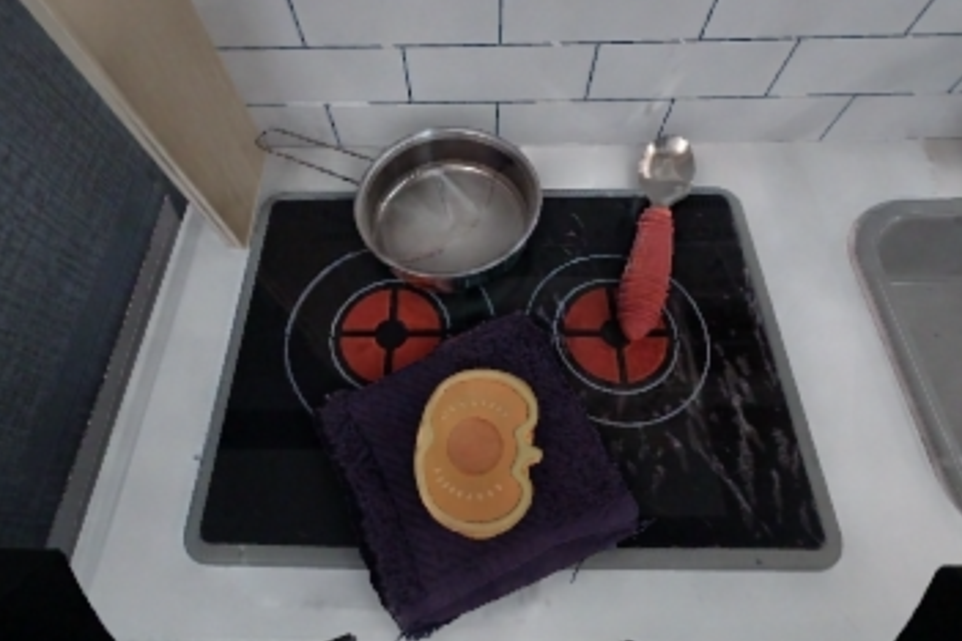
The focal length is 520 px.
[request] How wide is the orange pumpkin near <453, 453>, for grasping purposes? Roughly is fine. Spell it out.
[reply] Four centimetres.
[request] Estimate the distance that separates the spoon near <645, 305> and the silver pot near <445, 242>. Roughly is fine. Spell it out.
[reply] Eleven centimetres.
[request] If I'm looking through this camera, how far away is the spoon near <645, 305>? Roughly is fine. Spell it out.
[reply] Twenty-five centimetres.
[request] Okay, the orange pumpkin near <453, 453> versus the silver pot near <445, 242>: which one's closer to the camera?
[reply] The orange pumpkin.
